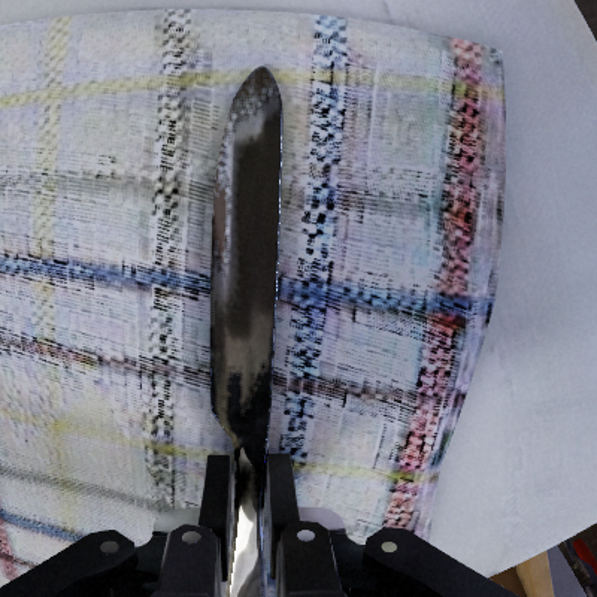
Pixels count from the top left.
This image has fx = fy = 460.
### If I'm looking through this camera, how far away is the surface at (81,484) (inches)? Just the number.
6.1

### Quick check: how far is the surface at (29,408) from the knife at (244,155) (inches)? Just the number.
4.7

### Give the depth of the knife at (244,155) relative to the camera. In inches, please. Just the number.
4.9

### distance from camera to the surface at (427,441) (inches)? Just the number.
5.6

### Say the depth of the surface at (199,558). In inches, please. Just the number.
3.4

